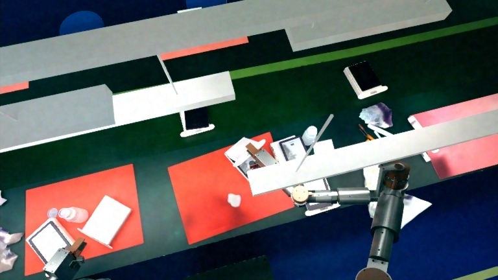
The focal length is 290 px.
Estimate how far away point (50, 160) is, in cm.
137.8
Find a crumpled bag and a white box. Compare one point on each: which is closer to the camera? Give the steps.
Crumpled bag: pixel (384, 120), depth ≈ 143.8 cm
White box: pixel (103, 225), depth ≈ 124.0 cm
Comparison: 124.0 < 143.8
Closer to the camera: white box
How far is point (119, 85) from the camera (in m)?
1.521
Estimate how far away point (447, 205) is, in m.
2.048
